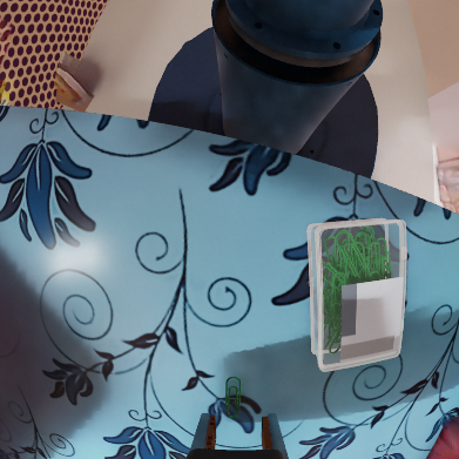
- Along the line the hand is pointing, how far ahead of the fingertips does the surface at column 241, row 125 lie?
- Still 11.1 inches.
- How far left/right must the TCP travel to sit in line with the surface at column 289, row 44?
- Around 1.4 inches to the right.
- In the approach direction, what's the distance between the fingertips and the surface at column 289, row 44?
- 2.7 inches forward.
